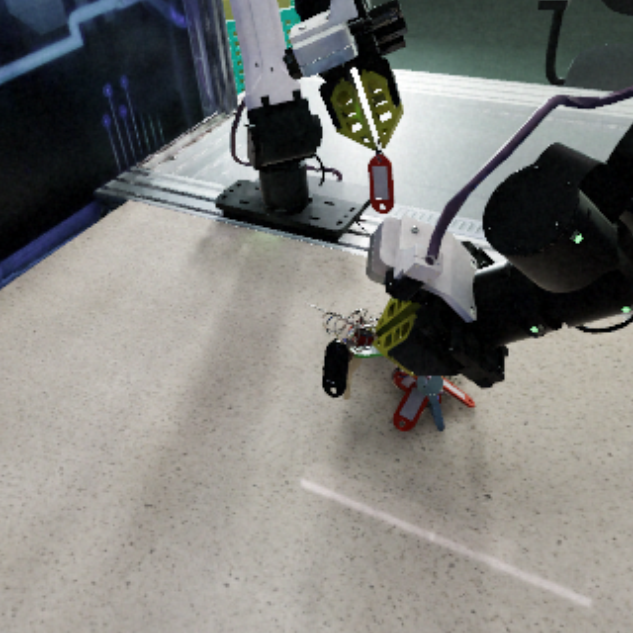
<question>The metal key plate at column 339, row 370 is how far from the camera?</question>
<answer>roughly 0.597 metres</answer>
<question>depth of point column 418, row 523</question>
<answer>roughly 0.570 metres</answer>
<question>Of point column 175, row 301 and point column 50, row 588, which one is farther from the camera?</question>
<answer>point column 175, row 301</answer>
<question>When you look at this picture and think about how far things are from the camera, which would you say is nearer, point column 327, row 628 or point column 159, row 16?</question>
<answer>point column 327, row 628</answer>
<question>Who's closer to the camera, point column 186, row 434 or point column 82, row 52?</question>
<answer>point column 186, row 434</answer>
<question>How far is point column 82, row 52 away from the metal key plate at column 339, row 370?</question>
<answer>roughly 0.678 metres</answer>
